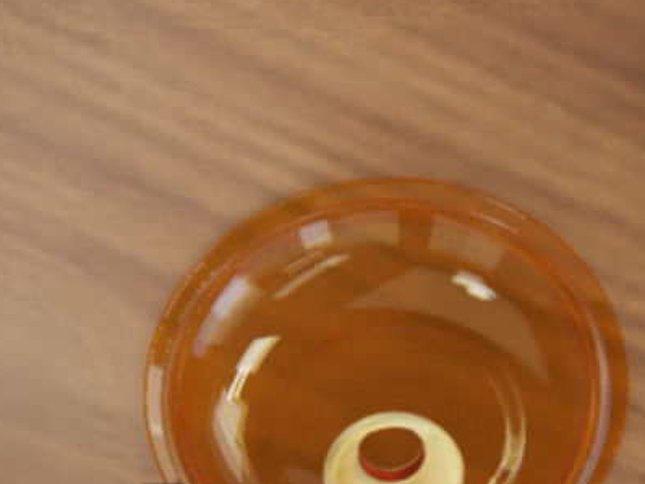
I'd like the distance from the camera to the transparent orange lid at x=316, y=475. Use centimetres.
20.2 cm.

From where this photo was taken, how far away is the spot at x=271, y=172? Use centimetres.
19.7 cm.

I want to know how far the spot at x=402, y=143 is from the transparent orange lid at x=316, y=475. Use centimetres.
6.0 cm.

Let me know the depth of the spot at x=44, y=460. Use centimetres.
21.9 cm.

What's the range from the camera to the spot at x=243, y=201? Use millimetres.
199 mm.

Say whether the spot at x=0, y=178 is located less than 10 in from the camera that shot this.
Yes.

